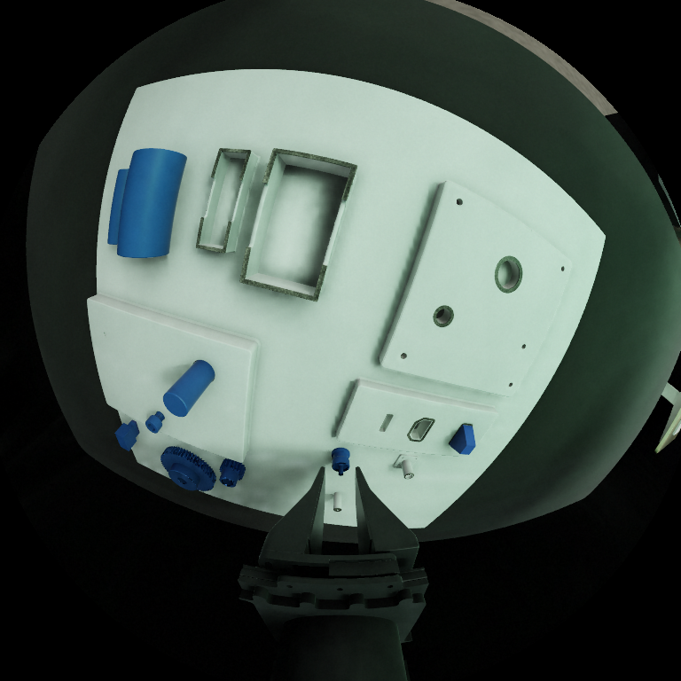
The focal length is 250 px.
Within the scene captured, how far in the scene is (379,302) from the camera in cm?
13.4

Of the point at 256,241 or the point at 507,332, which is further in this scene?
the point at 507,332

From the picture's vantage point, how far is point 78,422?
205mm

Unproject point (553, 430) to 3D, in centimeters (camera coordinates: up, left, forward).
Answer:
(-10.3, -24.3, 19.5)

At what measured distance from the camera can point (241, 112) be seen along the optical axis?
88mm

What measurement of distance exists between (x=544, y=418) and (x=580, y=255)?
162 mm

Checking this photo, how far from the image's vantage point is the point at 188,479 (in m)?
0.179

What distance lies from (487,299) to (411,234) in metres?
0.057

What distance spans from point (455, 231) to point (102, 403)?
0.360 metres

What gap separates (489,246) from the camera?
0.364ft

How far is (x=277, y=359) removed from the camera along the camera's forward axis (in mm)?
148

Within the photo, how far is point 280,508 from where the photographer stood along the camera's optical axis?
22.4 centimetres

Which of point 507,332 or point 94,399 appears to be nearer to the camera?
point 507,332

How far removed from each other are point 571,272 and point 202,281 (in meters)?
0.252

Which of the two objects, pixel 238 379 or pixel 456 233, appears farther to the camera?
pixel 238 379

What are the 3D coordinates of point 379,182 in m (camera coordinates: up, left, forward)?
(0.081, -0.020, 0.108)

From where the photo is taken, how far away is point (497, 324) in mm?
129
